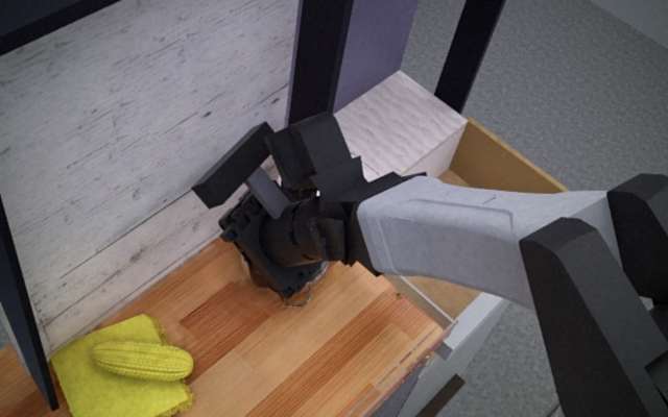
At what distance from the camera does point (414, 41) appear (cm)? Round it. Don't use digits. -> Two hundred forty-seven centimetres
Camera distance of the yellow corn cob @ (132, 357) (cm)? Round it. Don't use digits. -> Seventy centimetres
Say which is nearer to the lens: point (635, 211) or point (414, 272). -> Point (635, 211)
Give me the depth of point (583, 359). Measure in cm. Round it. Don't use digits. -> Thirty-four centimetres
For point (550, 314) and point (382, 230), which is farther from the camera? -> Point (382, 230)
Give me the depth of point (391, 10). Measure in cm. Round it. Don't use digits. -> Ninety-three centimetres
